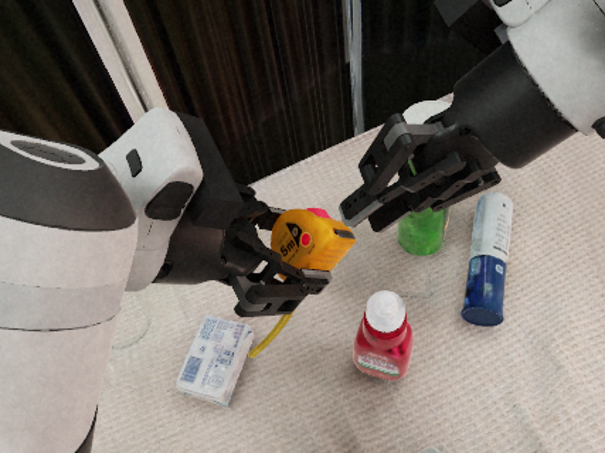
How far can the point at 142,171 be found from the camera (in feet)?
1.09

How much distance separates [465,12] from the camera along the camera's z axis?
0.34 metres

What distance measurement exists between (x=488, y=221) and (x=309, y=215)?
0.983ft

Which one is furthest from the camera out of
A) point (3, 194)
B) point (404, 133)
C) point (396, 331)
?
point (396, 331)

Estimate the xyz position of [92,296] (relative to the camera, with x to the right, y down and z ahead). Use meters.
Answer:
(-0.093, 0.031, 0.238)

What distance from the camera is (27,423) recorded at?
232 millimetres

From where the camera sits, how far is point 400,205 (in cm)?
43.2

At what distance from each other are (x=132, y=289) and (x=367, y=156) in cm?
18.7

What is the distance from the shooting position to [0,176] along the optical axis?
0.714 ft

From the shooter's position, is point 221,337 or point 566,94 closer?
point 566,94

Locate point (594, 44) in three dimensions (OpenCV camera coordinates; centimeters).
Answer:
(15.9, -9.9, 28.6)

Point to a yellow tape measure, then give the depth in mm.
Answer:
(313, 228), 459 mm

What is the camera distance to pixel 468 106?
0.34 metres

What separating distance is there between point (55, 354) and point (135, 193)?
0.407 ft

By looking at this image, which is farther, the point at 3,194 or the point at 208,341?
the point at 208,341

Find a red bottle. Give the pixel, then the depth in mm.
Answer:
(388,357), 542 mm

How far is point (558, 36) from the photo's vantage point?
0.30 meters

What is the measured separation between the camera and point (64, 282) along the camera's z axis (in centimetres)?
22.5

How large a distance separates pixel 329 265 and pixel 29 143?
274 mm
